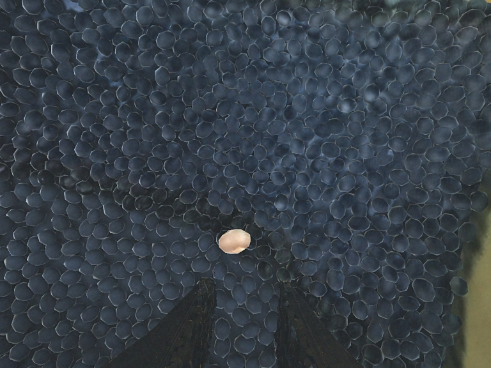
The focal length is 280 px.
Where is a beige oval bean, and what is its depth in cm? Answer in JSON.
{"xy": [234, 241], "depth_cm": 13.1}
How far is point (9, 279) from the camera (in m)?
0.132
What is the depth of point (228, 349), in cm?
13.3
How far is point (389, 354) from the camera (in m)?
0.119
